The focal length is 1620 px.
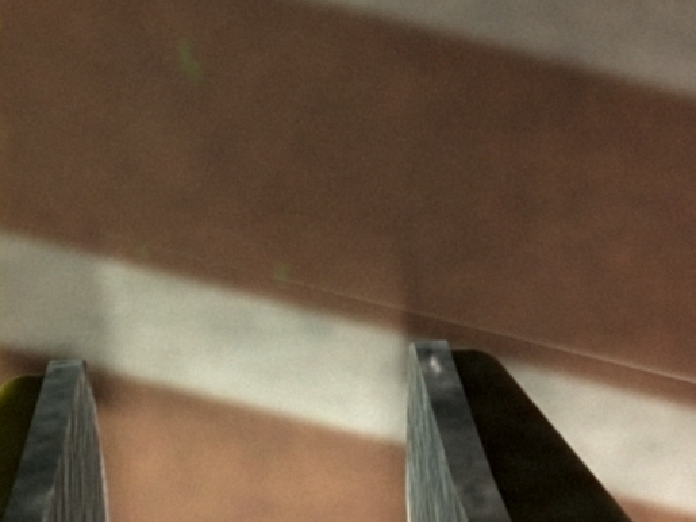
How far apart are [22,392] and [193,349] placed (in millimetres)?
18

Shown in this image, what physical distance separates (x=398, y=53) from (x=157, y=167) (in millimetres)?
16

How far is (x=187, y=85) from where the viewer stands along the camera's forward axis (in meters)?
0.093

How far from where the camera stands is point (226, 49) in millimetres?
92

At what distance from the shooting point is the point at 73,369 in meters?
0.085

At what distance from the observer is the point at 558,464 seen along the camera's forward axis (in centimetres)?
7.5

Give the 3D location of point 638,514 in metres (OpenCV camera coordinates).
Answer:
(0.019, 0.017, 0.109)

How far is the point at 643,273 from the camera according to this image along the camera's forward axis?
0.101 m

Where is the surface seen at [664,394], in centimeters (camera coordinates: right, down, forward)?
(2.0, 0.8, 10.5)

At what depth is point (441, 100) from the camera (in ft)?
0.309

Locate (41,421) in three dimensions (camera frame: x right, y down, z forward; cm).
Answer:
(-1.5, 0.8, 8.0)

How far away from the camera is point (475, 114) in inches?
3.73

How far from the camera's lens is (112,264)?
3.84 inches

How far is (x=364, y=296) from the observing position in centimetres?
10.0

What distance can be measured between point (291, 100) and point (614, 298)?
0.024 metres

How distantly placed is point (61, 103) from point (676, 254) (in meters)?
0.038

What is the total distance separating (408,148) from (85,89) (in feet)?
0.063
